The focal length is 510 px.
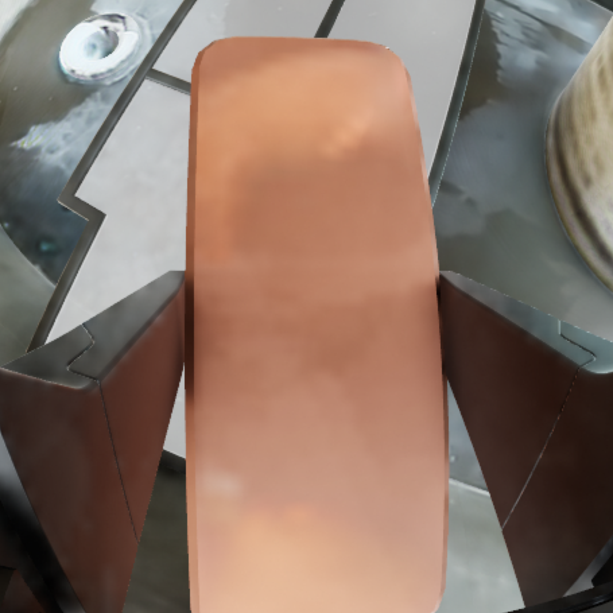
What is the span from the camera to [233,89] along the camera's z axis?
106 millimetres

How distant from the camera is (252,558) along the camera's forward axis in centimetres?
9.3

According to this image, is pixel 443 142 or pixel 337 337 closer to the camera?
pixel 337 337

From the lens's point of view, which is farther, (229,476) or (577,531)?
(229,476)

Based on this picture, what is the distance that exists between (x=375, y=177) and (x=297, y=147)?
0.018m

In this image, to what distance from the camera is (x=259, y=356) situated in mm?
99

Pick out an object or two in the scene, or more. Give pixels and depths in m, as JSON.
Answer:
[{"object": "brown wooden scrub brush", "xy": [268, 116], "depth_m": 0.106}]

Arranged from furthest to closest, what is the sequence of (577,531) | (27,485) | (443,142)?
(443,142) → (577,531) → (27,485)

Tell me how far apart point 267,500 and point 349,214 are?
0.199 feet

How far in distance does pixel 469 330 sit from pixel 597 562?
4.9 cm

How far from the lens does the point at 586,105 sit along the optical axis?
203 mm

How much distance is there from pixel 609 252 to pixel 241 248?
20.2 cm

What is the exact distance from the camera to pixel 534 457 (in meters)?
0.075

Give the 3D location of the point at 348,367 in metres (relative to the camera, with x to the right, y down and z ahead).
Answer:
(0.008, 0.012, 0.101)

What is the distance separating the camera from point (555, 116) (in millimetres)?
245

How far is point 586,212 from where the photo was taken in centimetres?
22.2

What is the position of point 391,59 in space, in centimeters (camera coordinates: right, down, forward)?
(2.2, -6.0, 11.3)

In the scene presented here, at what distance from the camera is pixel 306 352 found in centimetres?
10.0
